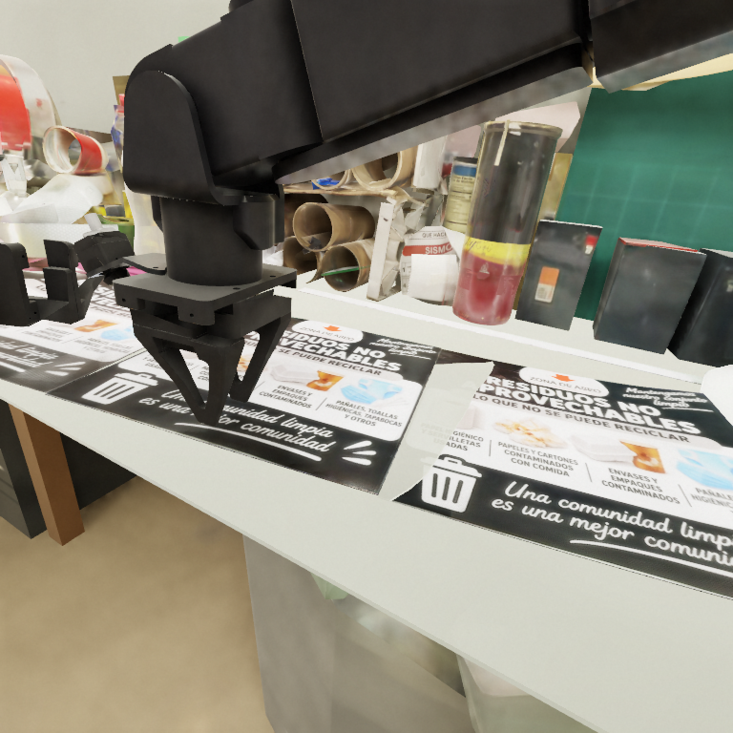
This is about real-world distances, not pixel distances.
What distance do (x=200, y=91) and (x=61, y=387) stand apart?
302 mm

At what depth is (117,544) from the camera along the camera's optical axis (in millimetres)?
1139

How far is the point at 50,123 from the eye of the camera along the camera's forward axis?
796 mm

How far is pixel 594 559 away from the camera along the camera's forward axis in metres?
0.251

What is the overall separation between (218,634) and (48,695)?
0.320 meters

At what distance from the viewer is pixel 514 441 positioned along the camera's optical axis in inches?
14.32

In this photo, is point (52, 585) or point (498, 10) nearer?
point (498, 10)

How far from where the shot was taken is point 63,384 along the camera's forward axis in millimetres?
373

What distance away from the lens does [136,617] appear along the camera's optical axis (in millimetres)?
965

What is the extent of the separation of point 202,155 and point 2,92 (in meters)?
0.860

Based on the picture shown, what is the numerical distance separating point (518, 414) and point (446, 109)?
0.317 m

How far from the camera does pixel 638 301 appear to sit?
0.609m

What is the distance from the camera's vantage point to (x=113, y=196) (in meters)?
0.769

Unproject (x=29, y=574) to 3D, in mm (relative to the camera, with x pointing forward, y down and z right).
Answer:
(1037, 524, -851)

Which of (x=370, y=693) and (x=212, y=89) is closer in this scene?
(x=212, y=89)

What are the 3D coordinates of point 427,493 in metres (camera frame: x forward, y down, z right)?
(0.292, 0.091, 0.043)

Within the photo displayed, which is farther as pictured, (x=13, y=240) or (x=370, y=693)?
(x=13, y=240)

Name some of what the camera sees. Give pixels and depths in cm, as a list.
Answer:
- black box (552,278): 65.3 cm
- black printed poster (550,475): 32.4 cm
